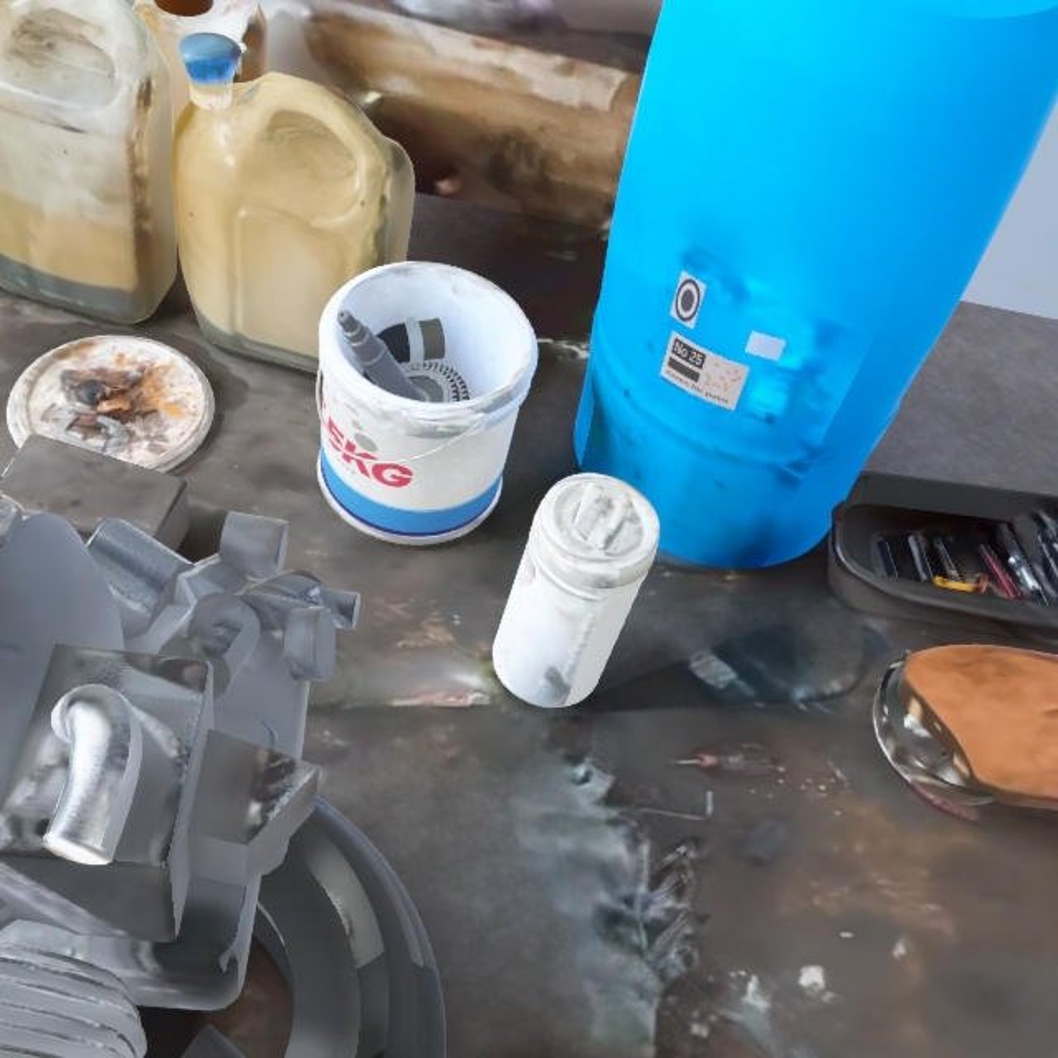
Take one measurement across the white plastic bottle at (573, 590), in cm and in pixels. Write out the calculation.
Actual span ≈ 9.4 cm
Edges: (517, 572), (629, 609)
Span in the image = sqrt((629 - 517)^2 + (609 - 572)^2) = 118 px
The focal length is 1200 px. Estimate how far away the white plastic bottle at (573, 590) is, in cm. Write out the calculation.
Distance from the camera = focal length * actual span / span in the image = 1200 * 9.4 / 118 = 95.6 cm
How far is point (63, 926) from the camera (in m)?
0.564
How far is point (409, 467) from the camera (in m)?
1.024
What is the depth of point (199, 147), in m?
1.066
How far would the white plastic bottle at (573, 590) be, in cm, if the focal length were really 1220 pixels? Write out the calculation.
Distance from the camera = focal length * actual span / span in the image = 1220 * 9.4 / 118 = 97.2 cm
